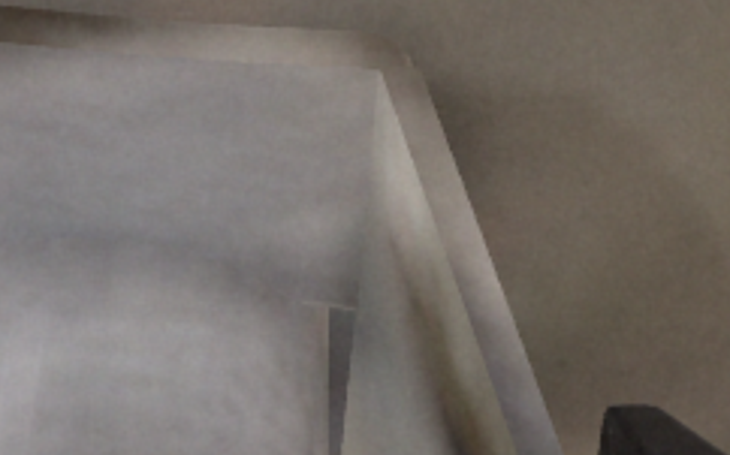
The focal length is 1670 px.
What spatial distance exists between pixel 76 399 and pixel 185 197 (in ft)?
0.04

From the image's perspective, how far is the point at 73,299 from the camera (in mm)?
83

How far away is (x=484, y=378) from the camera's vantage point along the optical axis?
0.07 m

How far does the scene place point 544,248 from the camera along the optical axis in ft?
0.38

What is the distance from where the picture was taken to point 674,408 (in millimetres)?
124

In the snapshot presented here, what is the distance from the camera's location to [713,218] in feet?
0.38

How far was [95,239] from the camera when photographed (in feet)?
0.28

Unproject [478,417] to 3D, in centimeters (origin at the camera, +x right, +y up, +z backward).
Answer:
(0.5, -0.8, -6.9)

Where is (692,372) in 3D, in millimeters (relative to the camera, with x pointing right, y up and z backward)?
(24, -10, -122)

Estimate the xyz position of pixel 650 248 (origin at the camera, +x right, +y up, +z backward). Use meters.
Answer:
(0.020, -0.001, -0.116)

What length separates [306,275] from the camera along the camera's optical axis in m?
0.09

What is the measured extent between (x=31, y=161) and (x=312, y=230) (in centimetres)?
1.4

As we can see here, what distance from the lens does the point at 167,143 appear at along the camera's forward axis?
7.9cm

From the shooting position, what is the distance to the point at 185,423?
0.262ft
